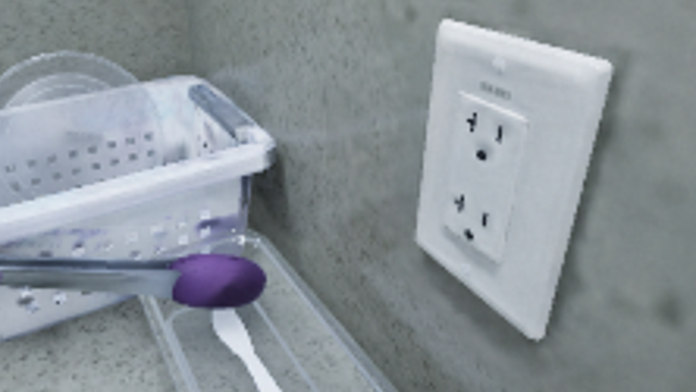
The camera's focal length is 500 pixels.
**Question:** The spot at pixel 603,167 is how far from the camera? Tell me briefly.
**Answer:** I'd estimate 18.7 centimeters.

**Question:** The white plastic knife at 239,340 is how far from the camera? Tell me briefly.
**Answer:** I'd estimate 39.0 centimeters.

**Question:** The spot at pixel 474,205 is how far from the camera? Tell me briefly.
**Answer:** I'd estimate 22.9 centimeters.

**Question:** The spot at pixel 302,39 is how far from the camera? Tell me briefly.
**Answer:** I'd estimate 32.9 centimeters.

